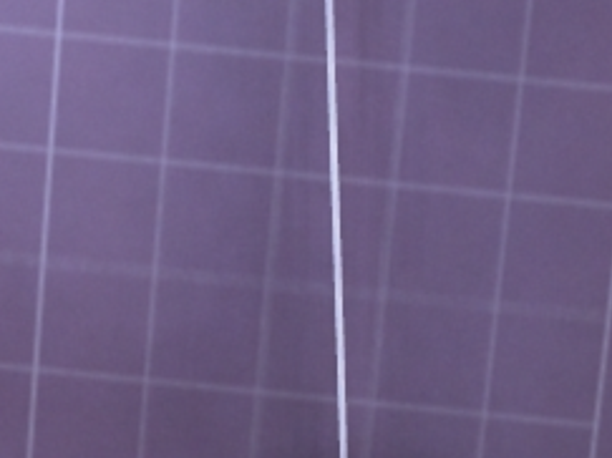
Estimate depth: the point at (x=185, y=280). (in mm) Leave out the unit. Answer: 157
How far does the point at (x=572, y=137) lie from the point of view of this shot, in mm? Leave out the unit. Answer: 153
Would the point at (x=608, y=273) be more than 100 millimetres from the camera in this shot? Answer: yes
